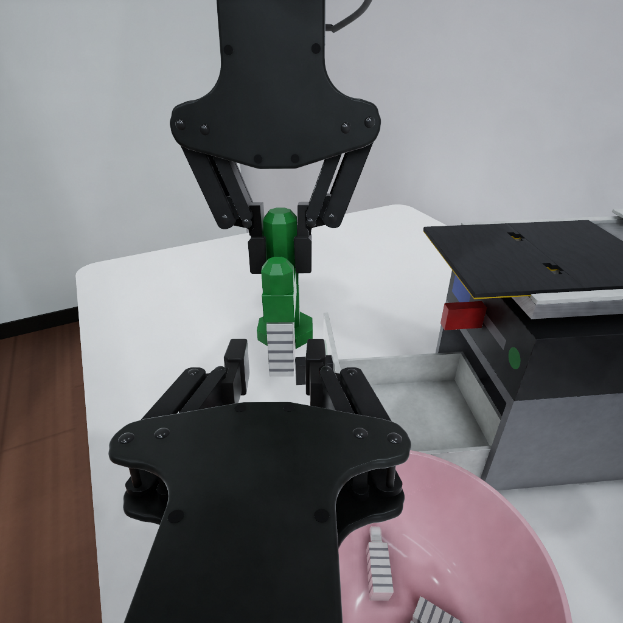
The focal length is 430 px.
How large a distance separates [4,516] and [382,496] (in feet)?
4.381

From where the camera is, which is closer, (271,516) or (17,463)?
(271,516)

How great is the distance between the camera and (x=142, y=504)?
0.134 metres

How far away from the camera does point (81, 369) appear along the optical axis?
156.0 centimetres

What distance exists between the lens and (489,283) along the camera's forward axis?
0.253 meters

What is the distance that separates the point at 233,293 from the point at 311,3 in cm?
43.3

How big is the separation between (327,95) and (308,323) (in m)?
0.112

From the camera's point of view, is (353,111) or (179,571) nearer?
(179,571)

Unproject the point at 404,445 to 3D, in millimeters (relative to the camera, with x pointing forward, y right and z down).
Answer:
(127, 27, 39)

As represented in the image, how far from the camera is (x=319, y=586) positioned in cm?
8.9

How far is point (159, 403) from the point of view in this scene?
0.151 meters

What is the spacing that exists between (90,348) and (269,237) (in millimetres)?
366

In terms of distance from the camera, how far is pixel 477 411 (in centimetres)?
37.5

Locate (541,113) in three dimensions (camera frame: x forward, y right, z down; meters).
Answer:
(0.558, 0.298, -0.257)

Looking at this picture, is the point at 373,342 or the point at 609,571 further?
the point at 373,342

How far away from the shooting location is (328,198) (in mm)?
200

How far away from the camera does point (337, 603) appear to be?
3.39 inches
